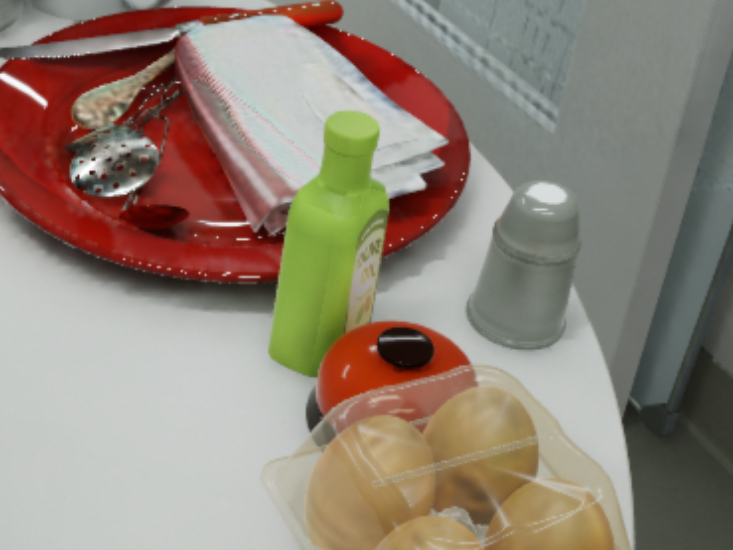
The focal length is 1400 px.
Tell me how far it is between point (104, 60) and the grey shaker at pixel (527, 275). Report lengths in inches. -> 11.4
How far is the grey shaker at pixel (527, 275) from me, looking through this camera in inches? -> 24.5
Can you tell how much farther the camera is from point (54, 143) than from point (88, 402) in inches? -> 5.3
Is point (104, 60) located more distant from the camera compared to point (702, 128)? Answer yes or no. -> No.
What's the depth of point (441, 276) in this frame in inches? -> 26.8
From where this photo was taken, how far away is point (726, 412) in inches? -> 66.0
